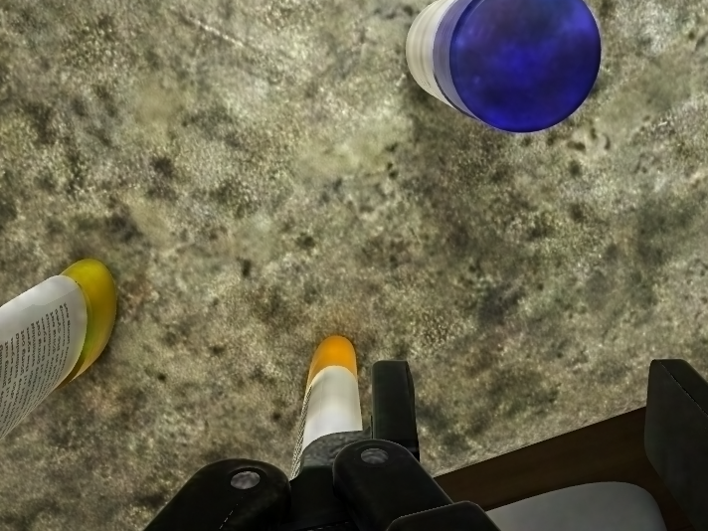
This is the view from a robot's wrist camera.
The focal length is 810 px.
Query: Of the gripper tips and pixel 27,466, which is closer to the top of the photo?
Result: The gripper tips
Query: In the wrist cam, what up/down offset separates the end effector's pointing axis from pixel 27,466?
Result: 10.2cm down
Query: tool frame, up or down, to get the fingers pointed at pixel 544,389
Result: Down
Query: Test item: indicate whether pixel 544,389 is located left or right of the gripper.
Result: Right
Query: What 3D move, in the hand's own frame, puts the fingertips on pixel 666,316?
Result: 9.0cm right, 3.9cm down, 15.8cm forward
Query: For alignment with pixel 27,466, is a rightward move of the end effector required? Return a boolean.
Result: False
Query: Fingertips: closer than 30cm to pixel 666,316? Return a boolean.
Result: True
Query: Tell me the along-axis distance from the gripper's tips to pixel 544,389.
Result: 15.7cm
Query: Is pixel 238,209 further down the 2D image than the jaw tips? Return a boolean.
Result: False
